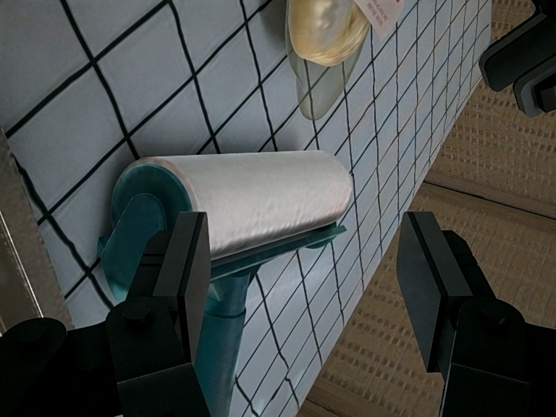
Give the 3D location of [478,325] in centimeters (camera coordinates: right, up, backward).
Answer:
(3.8, -2.2, -10.7)

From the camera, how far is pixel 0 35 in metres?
0.182

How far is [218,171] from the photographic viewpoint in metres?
0.243

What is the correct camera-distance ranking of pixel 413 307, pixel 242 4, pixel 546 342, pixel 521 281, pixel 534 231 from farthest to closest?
1. pixel 534 231
2. pixel 521 281
3. pixel 242 4
4. pixel 413 307
5. pixel 546 342

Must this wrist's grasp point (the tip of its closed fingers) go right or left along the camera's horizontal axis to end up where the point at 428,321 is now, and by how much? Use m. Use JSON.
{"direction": "right", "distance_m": 0.026}

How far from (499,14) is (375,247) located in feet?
2.079

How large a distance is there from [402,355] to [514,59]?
66.7 centimetres

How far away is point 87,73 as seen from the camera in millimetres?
214

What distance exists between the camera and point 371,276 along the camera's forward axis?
2.018 feet

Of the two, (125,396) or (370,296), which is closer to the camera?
(125,396)

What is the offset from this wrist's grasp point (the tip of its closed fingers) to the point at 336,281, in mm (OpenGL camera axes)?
(47, -57, -373)

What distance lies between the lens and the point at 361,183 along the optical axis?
50.5 centimetres

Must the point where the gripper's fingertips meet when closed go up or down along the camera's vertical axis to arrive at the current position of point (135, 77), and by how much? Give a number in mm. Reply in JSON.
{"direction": "up", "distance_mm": 65}

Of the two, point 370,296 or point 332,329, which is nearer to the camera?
point 332,329

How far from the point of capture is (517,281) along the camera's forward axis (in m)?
0.944

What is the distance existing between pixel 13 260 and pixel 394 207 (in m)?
0.478

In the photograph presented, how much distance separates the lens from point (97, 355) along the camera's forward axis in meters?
0.107

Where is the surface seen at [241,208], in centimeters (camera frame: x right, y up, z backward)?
(-1.6, 0.0, -24.7)

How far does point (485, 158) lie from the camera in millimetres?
1072

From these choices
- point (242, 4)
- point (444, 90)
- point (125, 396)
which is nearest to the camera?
point (125, 396)

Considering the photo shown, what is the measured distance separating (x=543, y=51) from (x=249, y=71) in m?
0.150

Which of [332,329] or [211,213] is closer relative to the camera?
[211,213]

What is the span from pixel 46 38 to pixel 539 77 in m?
0.206

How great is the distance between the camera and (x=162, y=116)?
25.6cm

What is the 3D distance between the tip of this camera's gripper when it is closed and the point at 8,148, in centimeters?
10.0

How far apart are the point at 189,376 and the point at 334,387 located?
2.605ft

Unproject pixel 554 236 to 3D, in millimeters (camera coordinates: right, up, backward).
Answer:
(490, -49, -1003)
